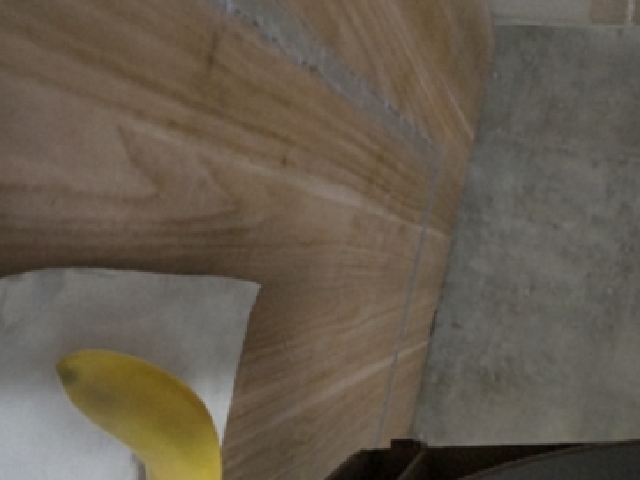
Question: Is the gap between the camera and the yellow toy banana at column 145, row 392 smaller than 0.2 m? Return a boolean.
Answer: False

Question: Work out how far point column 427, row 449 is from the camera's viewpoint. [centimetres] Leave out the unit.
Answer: 21.4

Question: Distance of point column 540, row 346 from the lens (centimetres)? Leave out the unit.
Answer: 94.7

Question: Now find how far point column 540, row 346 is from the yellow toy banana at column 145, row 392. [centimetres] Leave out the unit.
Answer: 82.4

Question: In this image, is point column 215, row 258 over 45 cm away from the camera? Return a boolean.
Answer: False

